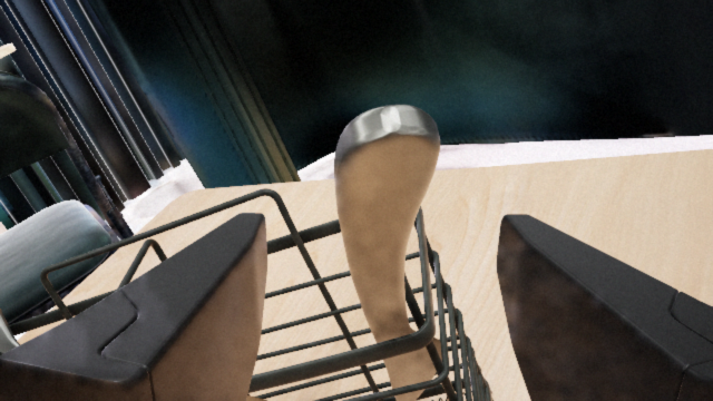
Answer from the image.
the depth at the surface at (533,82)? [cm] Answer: About 138.0 centimeters.
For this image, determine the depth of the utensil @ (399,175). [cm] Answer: About 11.5 centimeters.
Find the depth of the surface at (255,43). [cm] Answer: About 164.6 centimeters.
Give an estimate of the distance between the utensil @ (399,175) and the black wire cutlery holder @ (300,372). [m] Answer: About 0.107 meters.
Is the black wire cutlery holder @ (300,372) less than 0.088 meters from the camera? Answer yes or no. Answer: No.
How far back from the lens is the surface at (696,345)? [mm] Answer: About 65 millimeters.
